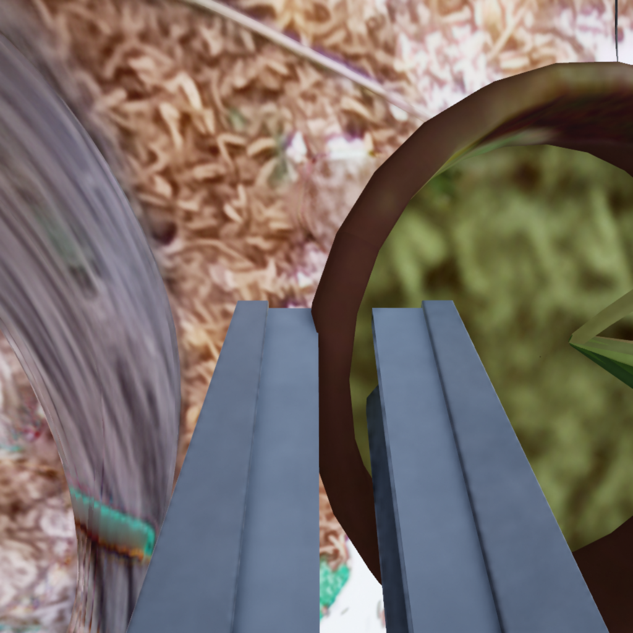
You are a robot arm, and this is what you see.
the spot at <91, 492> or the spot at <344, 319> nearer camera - The spot at <344, 319>.
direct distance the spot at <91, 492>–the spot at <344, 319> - 10 cm.
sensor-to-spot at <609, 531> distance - 13 cm.
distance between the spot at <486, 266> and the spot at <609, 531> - 6 cm.
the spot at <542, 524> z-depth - 6 cm.
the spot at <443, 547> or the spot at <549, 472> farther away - The spot at <549, 472>.
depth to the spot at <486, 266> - 12 cm.
